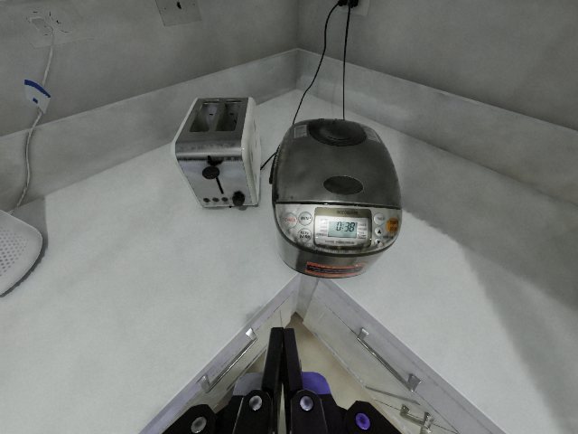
measured fingertip distance to the rice cooker at (320, 196) (centimeters): 21.5
alignment offset from the gripper axis to the toaster at (225, 146) (centimeters): 12.0 to the left; 16.2 up
jaw alignment to point (392, 165) (centimeters): 18.1 to the right; 12.2 up
lateral and vertical TCP move to point (446, 373) (centimeters): 26.3 to the right; 21.7 down
fingers to the toaster at (225, 146) forward along the gripper's axis (centimeters): 29.7
